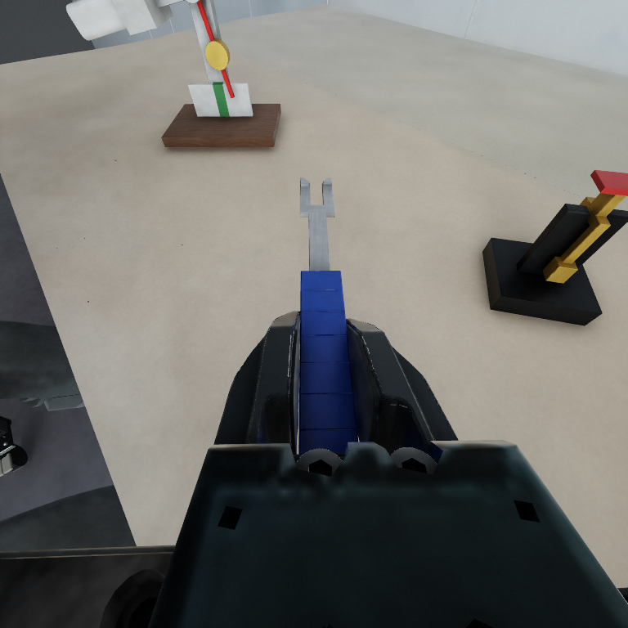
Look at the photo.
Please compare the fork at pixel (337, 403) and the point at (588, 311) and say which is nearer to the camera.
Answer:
The fork at pixel (337, 403) is nearer the lens.
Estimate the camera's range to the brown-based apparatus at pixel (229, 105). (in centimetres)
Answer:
Close to 31.9 centimetres.
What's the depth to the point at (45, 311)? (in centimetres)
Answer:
It's about 116.3 centimetres away.
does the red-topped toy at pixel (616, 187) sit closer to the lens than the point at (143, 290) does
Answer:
Yes.
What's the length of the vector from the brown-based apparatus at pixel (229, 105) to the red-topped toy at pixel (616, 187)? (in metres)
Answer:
Just about 0.347 metres.
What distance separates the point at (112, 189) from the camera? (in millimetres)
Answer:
Around 272 millimetres.
